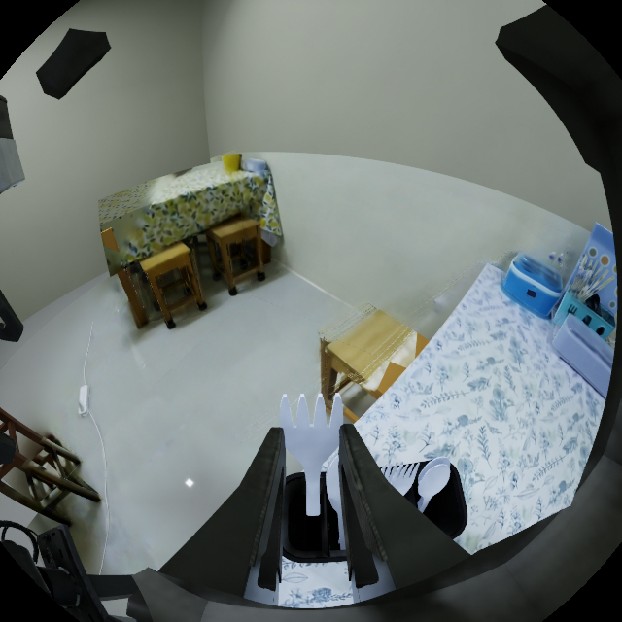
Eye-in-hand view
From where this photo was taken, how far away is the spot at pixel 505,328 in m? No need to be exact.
0.53

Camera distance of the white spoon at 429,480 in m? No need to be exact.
0.21

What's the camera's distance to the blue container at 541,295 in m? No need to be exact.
0.55

